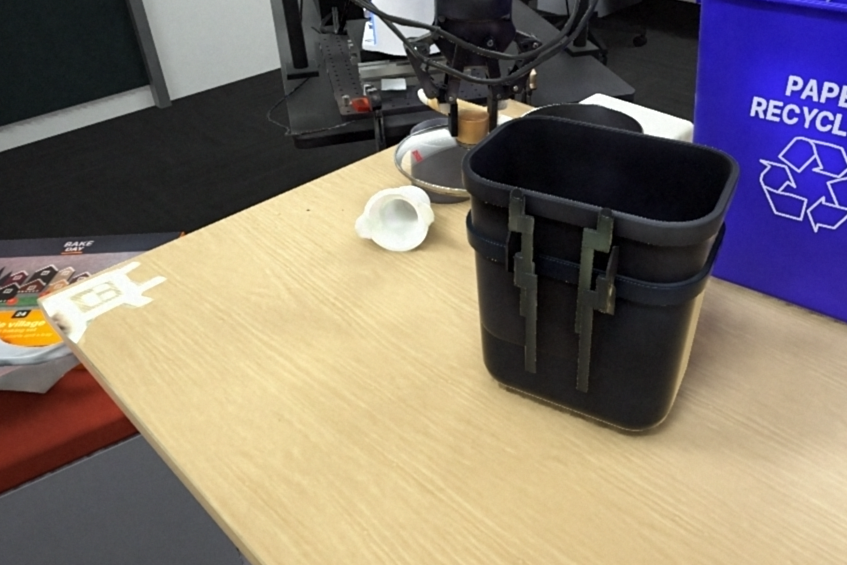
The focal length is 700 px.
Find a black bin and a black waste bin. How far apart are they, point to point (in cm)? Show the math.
Black bin: pixel (554, 178), depth ≈ 60.7 cm
Black waste bin: pixel (648, 325), depth ≈ 49.5 cm
Gap in the image plane ≈ 12.7 cm
Depth gap = 60.7 − 49.5 = 11.2 cm
Distance = √(gap in the image plane² + depth gap²) = √(12.7² + 11.2²) = 16.9 cm
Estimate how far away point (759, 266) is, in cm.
70.8
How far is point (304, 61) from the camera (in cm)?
134.1
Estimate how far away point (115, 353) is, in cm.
66.2
